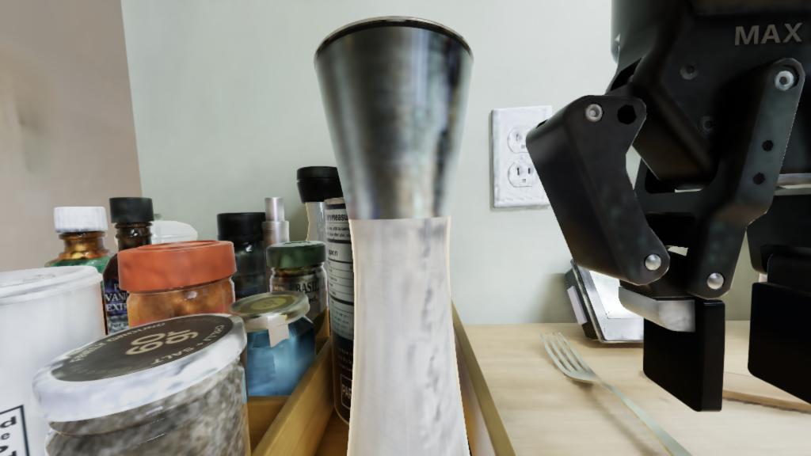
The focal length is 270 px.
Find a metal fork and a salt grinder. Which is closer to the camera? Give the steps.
Metal fork: at (664, 439), depth ~ 14.7 cm
Salt grinder: at (399, 401), depth ~ 10.0 cm
Compare the depths: 10.0 < 14.7
Closer: salt grinder
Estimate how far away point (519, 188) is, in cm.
31.4
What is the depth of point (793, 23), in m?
0.076
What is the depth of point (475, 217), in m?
0.324
